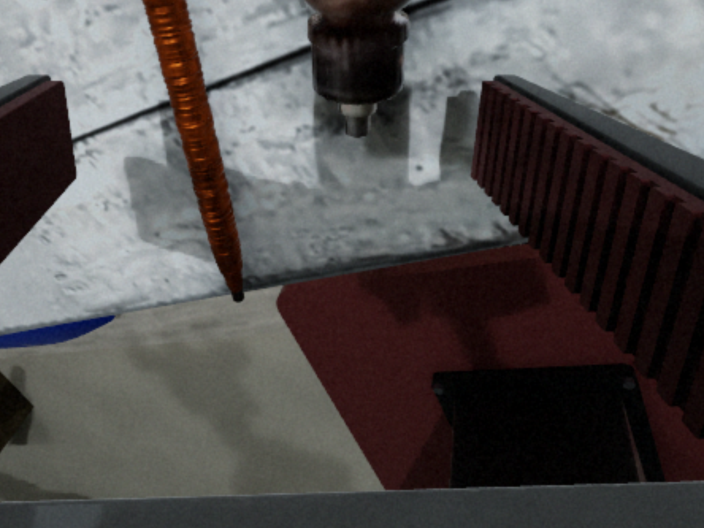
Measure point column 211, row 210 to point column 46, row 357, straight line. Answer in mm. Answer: 872 mm
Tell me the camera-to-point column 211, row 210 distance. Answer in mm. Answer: 185 mm
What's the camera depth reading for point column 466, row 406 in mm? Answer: 615 mm
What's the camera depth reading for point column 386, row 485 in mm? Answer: 821 mm
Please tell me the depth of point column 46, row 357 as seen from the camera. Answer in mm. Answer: 906 mm
